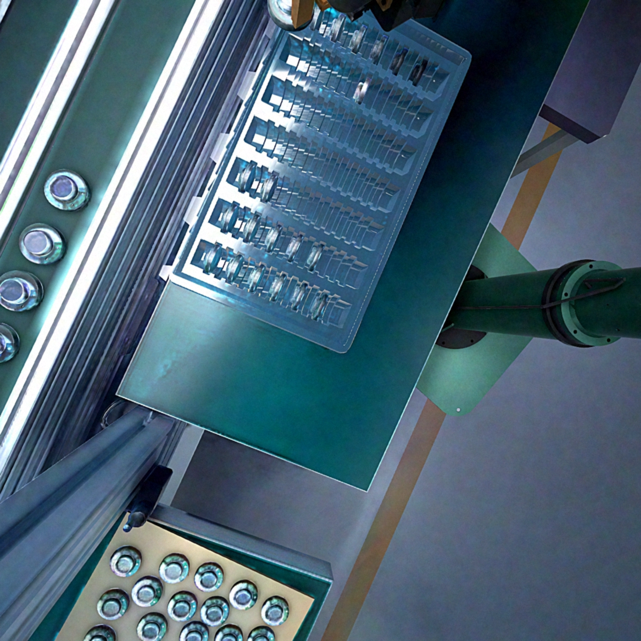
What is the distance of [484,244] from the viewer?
0.990 metres

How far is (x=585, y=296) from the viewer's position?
0.509 m

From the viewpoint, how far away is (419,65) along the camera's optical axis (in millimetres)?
381

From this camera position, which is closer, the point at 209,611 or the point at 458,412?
the point at 209,611

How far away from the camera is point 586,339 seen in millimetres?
539

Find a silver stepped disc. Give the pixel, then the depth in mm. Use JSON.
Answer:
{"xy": [242, 597], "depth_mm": 397}

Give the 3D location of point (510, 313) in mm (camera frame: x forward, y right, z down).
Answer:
(655, 365, -13)

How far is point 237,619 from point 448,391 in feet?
2.517

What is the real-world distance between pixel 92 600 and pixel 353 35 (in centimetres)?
69.3

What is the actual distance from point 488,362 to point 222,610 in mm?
886

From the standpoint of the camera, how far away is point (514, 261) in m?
1.003

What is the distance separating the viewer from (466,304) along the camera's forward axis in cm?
80.2

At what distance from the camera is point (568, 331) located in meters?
0.538

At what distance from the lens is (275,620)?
1.322ft

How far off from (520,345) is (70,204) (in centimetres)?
109.9

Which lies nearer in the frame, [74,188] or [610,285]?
[74,188]

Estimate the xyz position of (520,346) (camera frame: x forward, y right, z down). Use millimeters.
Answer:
(1015, 595, 77)

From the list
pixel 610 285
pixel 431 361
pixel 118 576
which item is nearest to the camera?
pixel 118 576
